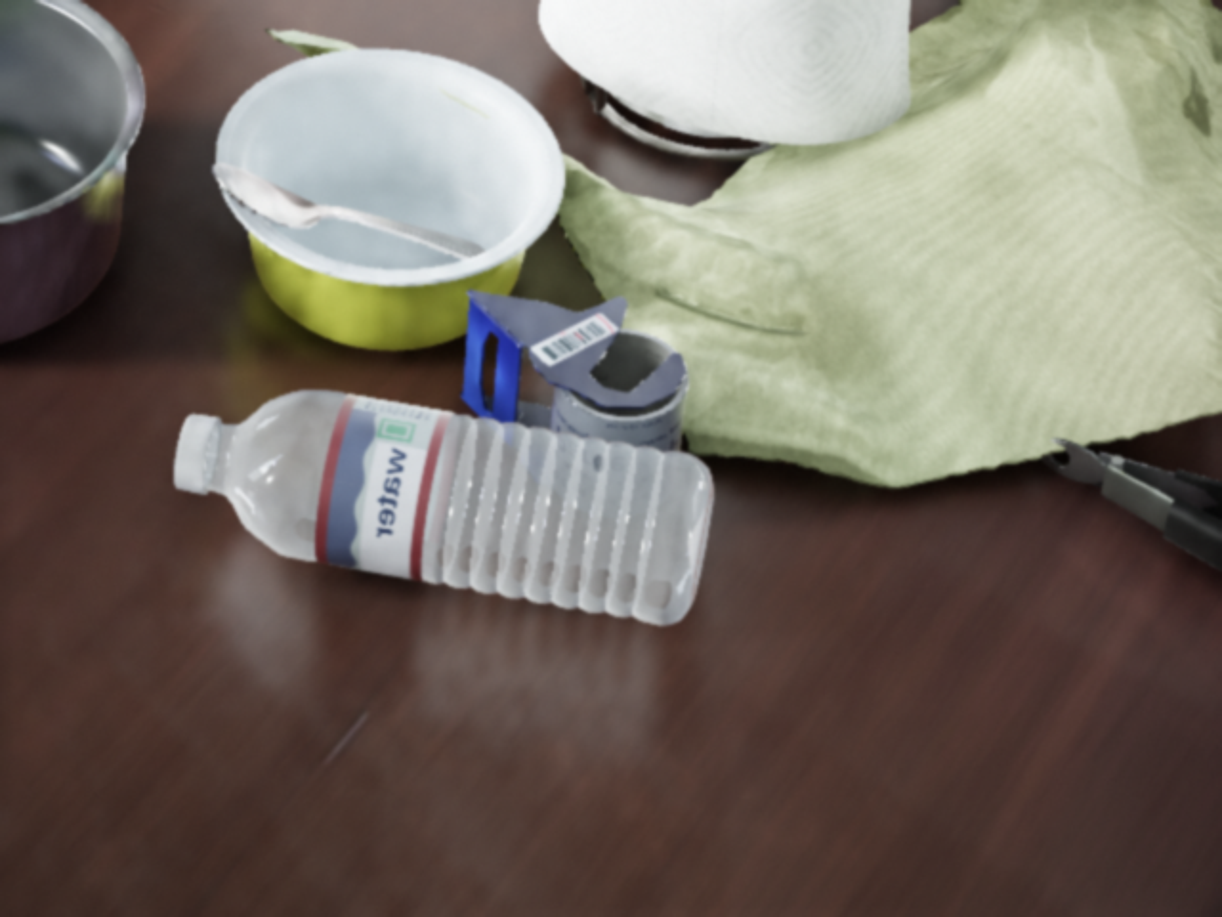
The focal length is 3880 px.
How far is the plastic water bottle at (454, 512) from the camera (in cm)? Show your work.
Physical size ≈ 6.2 cm
Endpoints: (442, 582), (471, 416)
Size in pixels = √((471 - 442)² + (582 - 416)²) = 169 px
Distance from the camera = focal length · physical size / size in pixels = 3880 · 6.2 / 169 = 142.3 cm
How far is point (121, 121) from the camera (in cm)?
152.5
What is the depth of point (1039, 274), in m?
1.520
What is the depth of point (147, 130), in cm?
161.1
